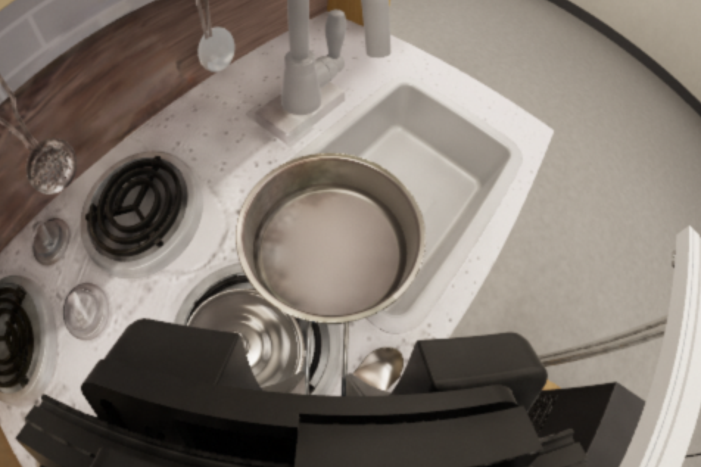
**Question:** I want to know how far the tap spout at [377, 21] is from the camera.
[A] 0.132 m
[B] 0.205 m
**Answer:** B

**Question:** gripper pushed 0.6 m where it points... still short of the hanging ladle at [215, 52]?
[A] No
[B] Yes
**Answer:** A

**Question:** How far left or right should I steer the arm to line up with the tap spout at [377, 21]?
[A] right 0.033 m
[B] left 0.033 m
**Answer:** A

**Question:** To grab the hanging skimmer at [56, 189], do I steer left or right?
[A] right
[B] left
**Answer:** B

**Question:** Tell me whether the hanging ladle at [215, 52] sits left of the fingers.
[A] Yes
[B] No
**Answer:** A

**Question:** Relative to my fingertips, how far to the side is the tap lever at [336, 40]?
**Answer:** right 0.005 m

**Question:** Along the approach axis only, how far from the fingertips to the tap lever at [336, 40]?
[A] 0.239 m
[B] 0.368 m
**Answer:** A

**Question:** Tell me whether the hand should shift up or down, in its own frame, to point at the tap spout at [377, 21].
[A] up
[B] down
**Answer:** A

